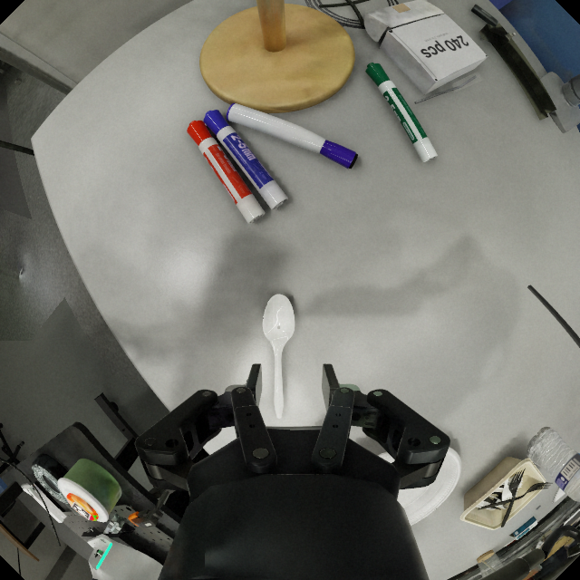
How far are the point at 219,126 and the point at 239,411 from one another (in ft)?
0.76

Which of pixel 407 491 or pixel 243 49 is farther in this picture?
pixel 407 491

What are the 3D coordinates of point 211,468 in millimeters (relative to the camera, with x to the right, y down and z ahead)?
(-30, 68, 85)

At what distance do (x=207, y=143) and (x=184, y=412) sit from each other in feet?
0.72

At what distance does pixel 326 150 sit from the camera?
0.22 meters

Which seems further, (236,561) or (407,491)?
(407,491)

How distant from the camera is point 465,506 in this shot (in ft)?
0.92

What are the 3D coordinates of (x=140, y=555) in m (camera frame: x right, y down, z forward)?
(-0.294, 0.522, 0.287)

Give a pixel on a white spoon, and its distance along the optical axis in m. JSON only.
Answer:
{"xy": [272, 318], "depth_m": 0.257}

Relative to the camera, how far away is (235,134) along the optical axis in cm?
21.6

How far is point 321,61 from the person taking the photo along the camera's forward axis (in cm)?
20.1

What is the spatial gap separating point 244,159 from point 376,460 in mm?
236

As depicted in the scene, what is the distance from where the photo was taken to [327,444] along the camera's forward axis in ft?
0.31

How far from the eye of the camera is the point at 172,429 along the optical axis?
10.3 cm

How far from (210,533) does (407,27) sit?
15.28 inches

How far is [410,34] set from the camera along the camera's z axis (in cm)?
17.4

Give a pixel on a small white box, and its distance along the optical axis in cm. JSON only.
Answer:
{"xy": [436, 36], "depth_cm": 17.3}

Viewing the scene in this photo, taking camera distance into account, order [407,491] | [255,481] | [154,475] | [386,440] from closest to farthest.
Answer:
[255,481] → [154,475] → [386,440] → [407,491]

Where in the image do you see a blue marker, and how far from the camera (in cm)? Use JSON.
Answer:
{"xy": [274, 199], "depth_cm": 22.4}

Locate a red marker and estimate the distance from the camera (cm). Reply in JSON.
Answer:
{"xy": [233, 188], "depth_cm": 22.2}

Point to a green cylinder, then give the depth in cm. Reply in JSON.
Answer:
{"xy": [92, 482], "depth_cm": 26.8}

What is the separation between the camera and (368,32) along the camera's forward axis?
0.648 feet

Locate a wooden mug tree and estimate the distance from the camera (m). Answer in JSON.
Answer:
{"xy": [294, 38], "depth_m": 0.196}
